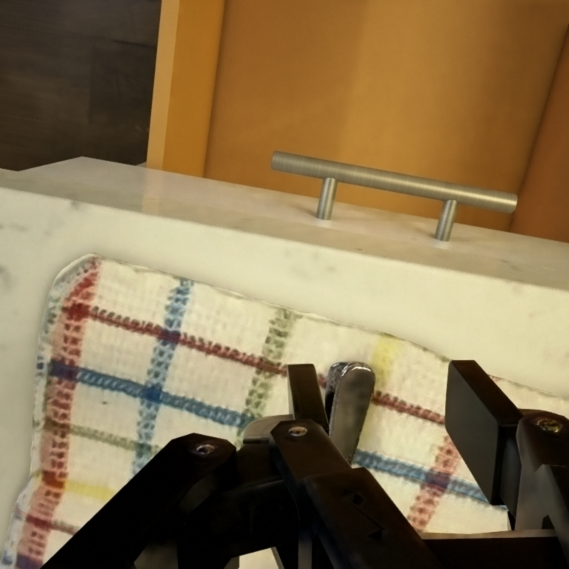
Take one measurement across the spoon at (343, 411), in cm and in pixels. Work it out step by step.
Real size ≈ 1.5 cm
Edge pixels: (332, 408), (365, 417)
Size in the image = √((365 - 332)² + (417 - 408)²) = 34 px
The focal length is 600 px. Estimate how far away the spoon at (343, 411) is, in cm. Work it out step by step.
Distance = focal length × real size / size in the image = 600 × 1.5 / 34 = 26.5 cm
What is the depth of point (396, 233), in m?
0.37
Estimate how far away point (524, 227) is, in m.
0.63
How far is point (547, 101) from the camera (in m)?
0.63
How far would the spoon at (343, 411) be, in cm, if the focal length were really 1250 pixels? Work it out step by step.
Distance = focal length × real size / size in the image = 1250 × 1.5 / 34 = 55.1 cm
